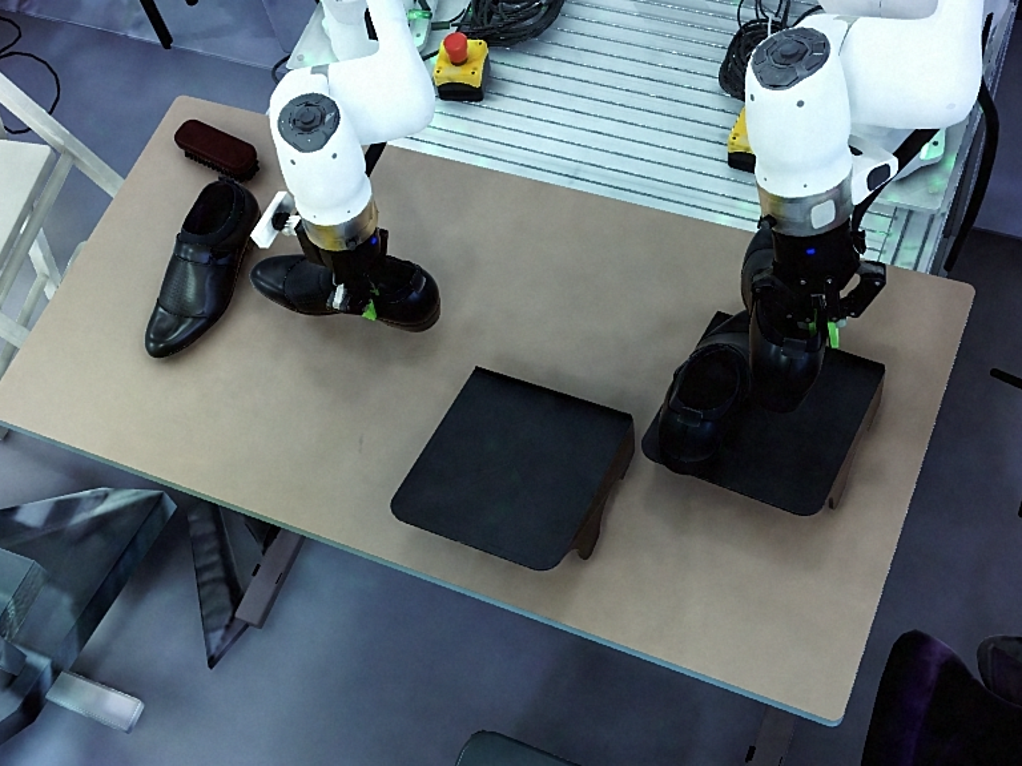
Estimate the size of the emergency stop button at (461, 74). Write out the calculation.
Actual size ≈ 9.7 cm
Edges: (455, 100), (469, 40)
Apparent size = √((469 − 455)² + (100 − 40)²) = 62 px
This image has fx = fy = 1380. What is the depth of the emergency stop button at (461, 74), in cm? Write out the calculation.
Distance = focal length × actual size ÷ apparent size = 1380 × 9.7 ÷ 62 = 215.9 cm
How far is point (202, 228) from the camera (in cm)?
195.1
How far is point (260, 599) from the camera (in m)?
2.646
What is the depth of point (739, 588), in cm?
159.8
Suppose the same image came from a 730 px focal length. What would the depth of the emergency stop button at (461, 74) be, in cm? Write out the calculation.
Distance = focal length × actual size ÷ apparent size = 730 × 9.7 ÷ 62 = 114.2 cm
